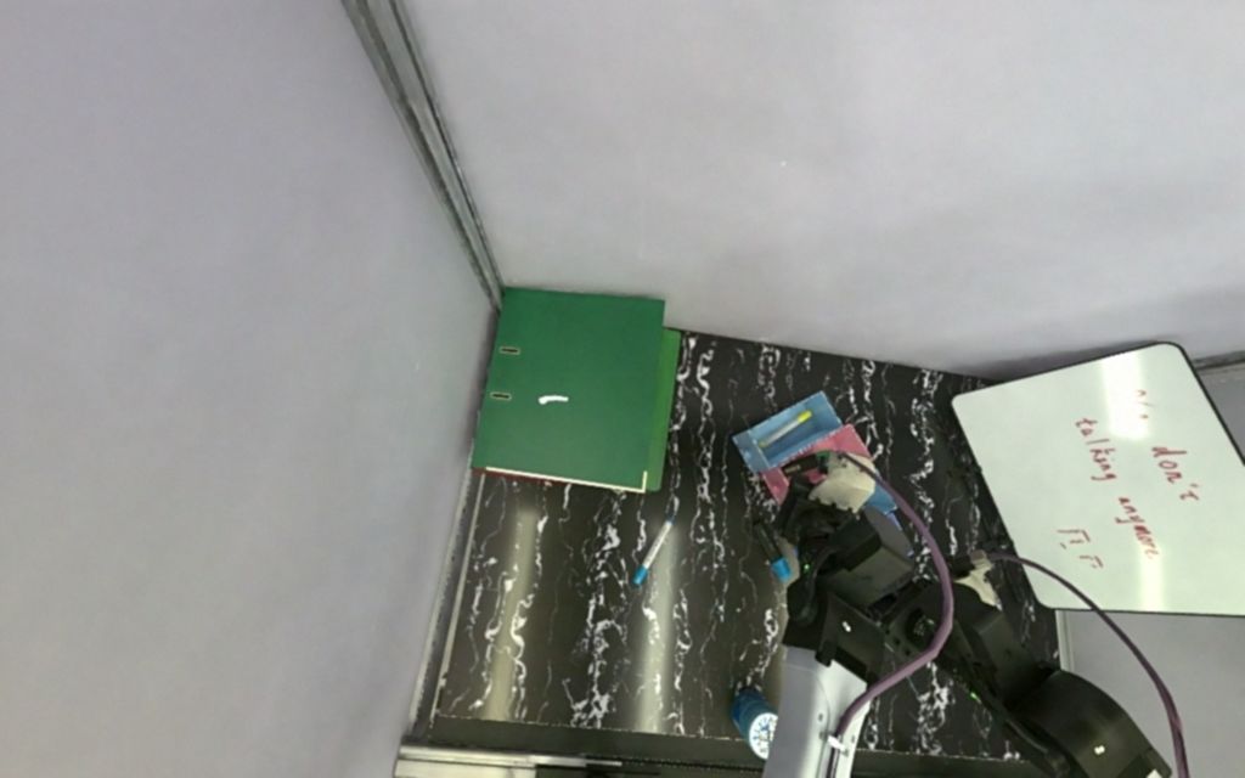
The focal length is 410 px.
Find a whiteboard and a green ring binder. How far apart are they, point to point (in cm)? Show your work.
Whiteboard: at (1097, 502), depth ≈ 70.4 cm
Green ring binder: at (608, 365), depth ≈ 67.6 cm
Gap in the image plane ≈ 86.9 cm
Depth gap = 70.4 - 67.6 = 2.8 cm
Total distance = √(gap in the image plane² + depth gap²) = √(86.9² + 2.8²) = 86.9 cm
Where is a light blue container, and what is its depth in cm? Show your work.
Pixel: (806, 434)
Opposite edges: (743, 457), (832, 409)
Size in pixels = √((832 - 743)² + (457 - 409)²) = 101 px
Physical size ≈ 19.1 cm
Distance = focal length × physical size / size in pixels = 410 × 19.1 / 101 = 77.5 cm
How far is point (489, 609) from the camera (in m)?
0.69
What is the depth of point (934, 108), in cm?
32.9
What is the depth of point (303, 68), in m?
0.25
